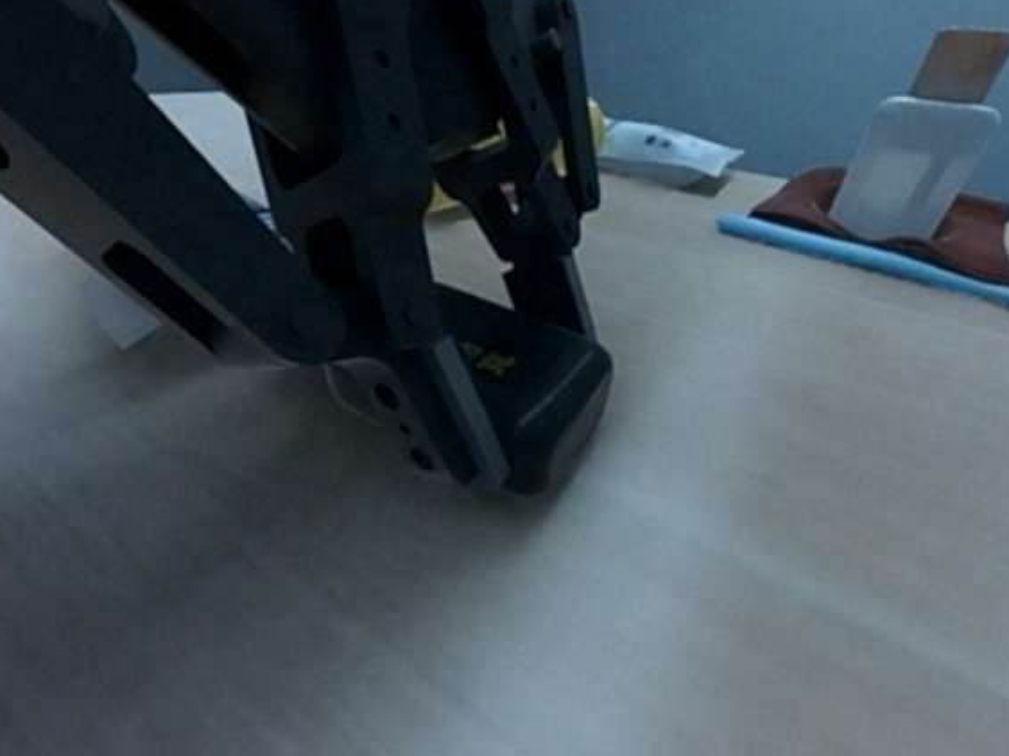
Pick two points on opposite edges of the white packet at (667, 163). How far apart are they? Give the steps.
Actual span ≈ 4.6 cm
Edges: (664, 182), (674, 130)
Apparent span = √((674 − 664)² + (182 − 130)²) = 53 px
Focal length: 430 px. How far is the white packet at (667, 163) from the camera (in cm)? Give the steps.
Distance = focal length × actual span ÷ apparent span = 430 × 4.6 ÷ 53 = 37.3 cm
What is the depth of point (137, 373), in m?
0.140
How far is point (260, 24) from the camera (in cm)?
6.0
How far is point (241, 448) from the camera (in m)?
0.119
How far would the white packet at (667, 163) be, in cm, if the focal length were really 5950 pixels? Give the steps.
Distance = focal length × actual span ÷ apparent span = 5950 × 4.6 ÷ 53 = 516.4 cm
